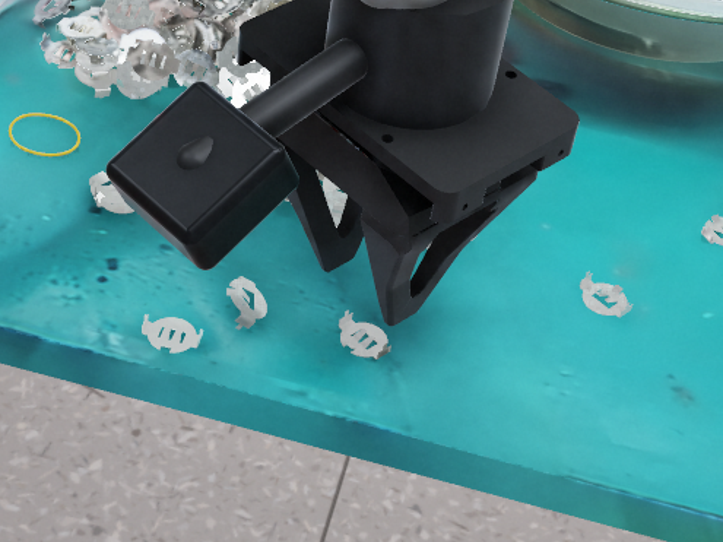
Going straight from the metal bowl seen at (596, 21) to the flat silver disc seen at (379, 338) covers 19.0 cm.
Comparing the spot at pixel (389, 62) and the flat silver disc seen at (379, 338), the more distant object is the flat silver disc seen at (379, 338).
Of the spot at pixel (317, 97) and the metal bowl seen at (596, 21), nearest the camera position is the spot at pixel (317, 97).
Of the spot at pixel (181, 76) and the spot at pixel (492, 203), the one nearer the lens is the spot at pixel (492, 203).
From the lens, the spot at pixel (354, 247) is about 69.6 cm away.
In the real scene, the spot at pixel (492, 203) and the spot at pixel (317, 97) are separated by 8.7 cm, point to point.
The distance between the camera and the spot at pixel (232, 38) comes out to 77.2 cm.
